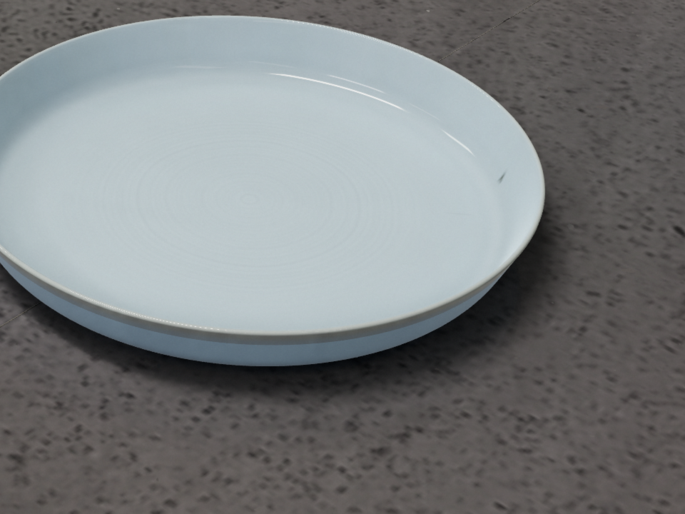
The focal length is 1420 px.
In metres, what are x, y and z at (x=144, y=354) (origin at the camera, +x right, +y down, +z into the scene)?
(-0.050, 0.025, 0.359)

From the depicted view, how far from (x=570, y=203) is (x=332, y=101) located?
3.41 inches

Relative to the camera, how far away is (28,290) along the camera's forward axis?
1.202 feet

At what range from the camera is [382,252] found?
1.314ft

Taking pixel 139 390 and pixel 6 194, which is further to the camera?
pixel 6 194

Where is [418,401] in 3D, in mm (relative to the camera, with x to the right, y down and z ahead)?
(19, 36, 355)

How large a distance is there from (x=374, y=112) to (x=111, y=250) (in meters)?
0.12

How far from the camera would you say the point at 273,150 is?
1.441 ft

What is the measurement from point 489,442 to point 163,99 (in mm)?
175

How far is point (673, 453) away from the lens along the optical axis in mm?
348

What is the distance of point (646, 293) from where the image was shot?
1.318ft

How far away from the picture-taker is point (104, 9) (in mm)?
512

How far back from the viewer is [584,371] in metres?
0.37

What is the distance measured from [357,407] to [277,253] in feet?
0.20

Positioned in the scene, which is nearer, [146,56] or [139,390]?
[139,390]

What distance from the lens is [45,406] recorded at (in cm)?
34.0

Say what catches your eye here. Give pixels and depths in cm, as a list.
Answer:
- light blue plate (239,200): 41.5 cm

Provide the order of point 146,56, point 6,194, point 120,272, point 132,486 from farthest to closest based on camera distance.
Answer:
point 146,56, point 6,194, point 120,272, point 132,486
